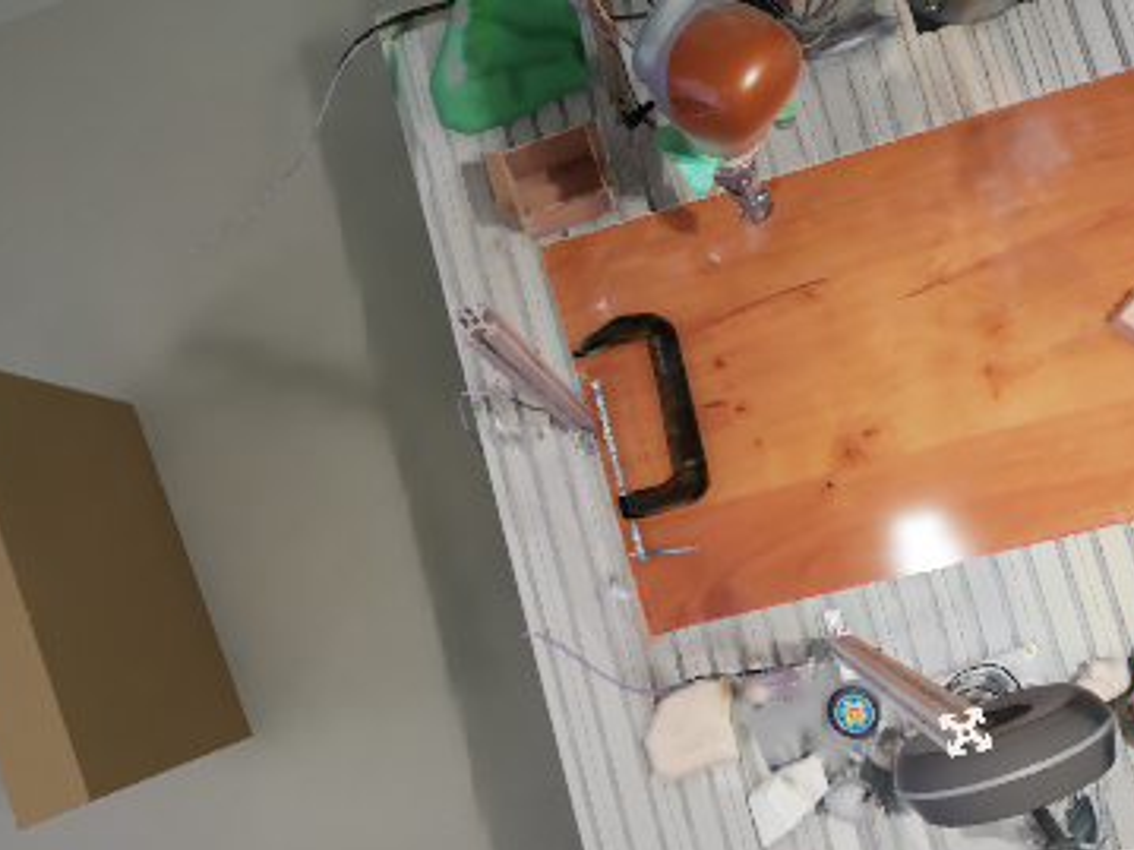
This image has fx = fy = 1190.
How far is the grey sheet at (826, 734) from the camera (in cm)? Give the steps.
Actual size ≈ 11.3 cm
Endpoints: (802, 696), (846, 767)
Size in the image = √((846 − 802)² + (767 − 696)²) = 84 px
Depth = focal length × actual size ÷ size in the image = 1190 × 11.3 ÷ 84 = 160.1 cm
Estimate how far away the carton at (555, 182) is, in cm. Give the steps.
Actual size ≈ 16.5 cm
Endpoints: (496, 201), (609, 165)
Size in the image = √((609 − 496)² + (201 − 165)²) = 119 px
Depth = focal length × actual size ÷ size in the image = 1190 × 16.5 ÷ 119 = 165.0 cm
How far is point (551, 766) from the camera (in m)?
2.481
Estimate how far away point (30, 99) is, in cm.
285.0
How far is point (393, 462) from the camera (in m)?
2.600
